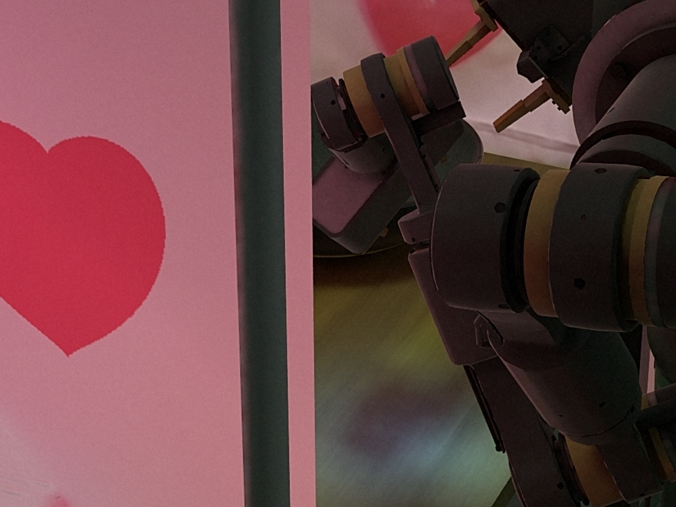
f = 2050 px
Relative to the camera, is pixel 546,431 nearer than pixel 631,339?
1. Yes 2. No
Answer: 1
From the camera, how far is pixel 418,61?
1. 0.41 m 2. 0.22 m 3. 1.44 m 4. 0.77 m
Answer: 3
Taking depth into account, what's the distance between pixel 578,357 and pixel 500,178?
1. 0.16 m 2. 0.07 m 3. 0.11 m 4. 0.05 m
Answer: 1
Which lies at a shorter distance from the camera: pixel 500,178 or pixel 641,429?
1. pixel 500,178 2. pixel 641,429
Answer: 1
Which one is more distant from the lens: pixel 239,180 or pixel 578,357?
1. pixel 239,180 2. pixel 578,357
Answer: 2
